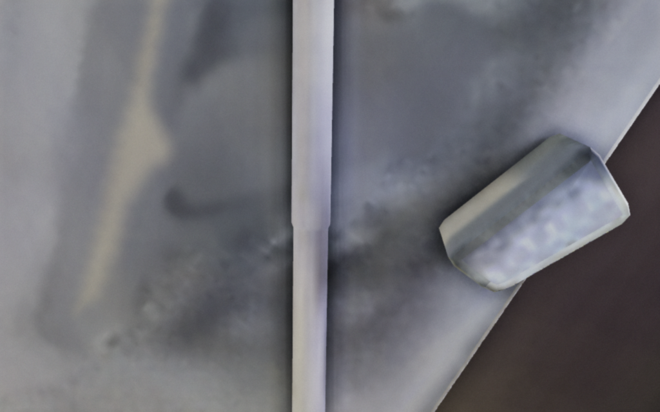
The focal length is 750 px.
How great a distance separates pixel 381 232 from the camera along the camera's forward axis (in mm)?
119

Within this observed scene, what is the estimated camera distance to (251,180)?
0.119 meters

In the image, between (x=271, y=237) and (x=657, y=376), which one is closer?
(x=271, y=237)

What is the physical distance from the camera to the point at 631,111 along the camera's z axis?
11.2cm

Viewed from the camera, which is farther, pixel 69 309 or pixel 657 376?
pixel 657 376

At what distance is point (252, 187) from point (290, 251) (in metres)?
0.012

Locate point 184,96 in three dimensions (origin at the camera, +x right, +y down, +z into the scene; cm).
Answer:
(-2.3, -1.7, 11.7)

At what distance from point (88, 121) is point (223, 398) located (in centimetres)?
5.1

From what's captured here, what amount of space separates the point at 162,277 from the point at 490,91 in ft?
0.196

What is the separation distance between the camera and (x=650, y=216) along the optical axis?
14.9 cm

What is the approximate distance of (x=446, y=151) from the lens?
115mm

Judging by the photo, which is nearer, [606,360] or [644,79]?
[644,79]

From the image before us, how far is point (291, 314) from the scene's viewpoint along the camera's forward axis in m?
0.123

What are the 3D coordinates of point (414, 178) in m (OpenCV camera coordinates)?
(0.013, -0.004, 0.117)

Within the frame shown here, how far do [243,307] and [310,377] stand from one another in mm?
16

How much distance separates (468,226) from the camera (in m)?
0.103

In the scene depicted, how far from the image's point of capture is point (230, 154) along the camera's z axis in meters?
0.118
